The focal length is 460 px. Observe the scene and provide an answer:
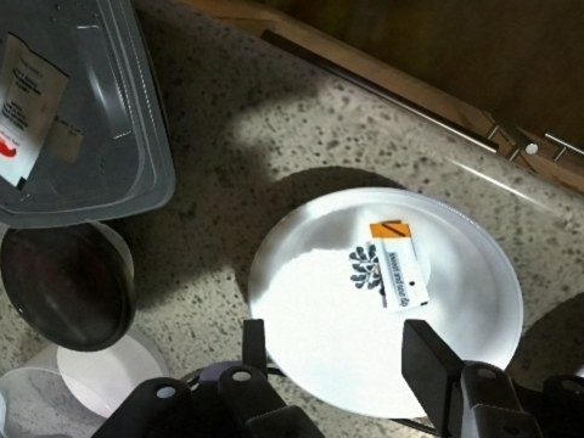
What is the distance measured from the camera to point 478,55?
3.377 feet

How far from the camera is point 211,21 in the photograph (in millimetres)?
291

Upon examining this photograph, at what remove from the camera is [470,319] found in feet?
0.93

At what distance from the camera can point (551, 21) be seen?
3.214 ft

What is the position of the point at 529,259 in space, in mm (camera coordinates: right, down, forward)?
(148, 25, 297)

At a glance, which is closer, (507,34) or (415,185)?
(415,185)

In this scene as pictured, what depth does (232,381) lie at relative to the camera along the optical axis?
0.11 metres

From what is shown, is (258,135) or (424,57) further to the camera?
(424,57)

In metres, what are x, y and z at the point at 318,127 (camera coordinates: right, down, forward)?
(0.016, -0.059, 0.294)

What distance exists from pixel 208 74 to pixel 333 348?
201 millimetres

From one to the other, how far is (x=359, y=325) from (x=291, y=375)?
0.06 m

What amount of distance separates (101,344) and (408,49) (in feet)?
3.13

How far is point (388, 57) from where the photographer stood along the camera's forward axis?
106.8cm

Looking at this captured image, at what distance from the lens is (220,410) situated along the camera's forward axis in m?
0.11

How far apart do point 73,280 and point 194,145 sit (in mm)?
129

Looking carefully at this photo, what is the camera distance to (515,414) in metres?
0.10

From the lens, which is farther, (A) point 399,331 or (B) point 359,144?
(A) point 399,331
